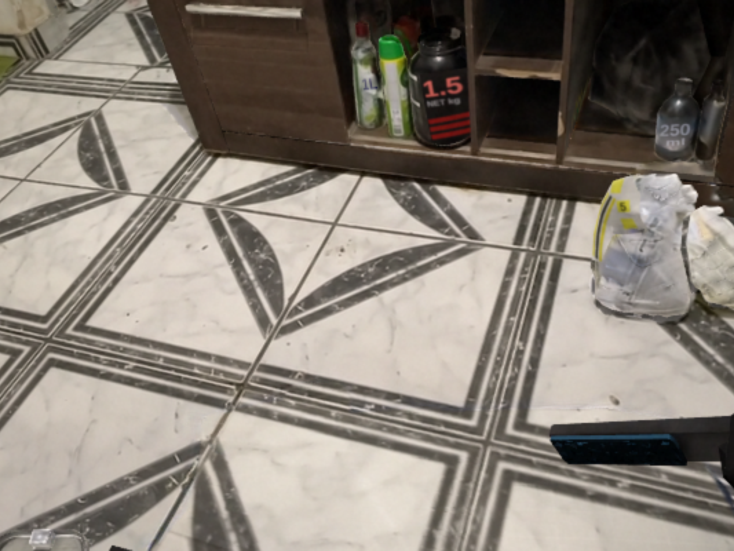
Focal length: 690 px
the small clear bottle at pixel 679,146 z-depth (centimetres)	132
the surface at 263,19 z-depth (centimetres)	143
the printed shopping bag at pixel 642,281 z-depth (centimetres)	115
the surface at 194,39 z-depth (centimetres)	154
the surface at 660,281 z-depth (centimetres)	114
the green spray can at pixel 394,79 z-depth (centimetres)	145
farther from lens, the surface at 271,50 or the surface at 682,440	surface at 271,50
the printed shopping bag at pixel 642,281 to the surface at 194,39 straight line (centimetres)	107
